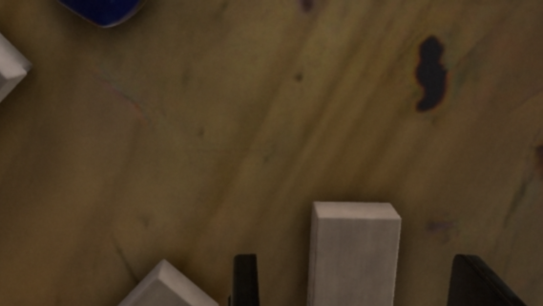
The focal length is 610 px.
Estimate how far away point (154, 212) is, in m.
0.197
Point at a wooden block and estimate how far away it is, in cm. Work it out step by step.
Pixel: (369, 261)
Opposite edges: (307, 289), (393, 294)
Apparent size = √((393 − 307)² + (294 − 289)²) = 86 px
Actual size ≈ 2.7 cm
Distance = focal length × actual size / apparent size = 610 × 2.7 / 86 = 19.2 cm
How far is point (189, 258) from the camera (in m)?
0.201
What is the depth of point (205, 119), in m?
0.188
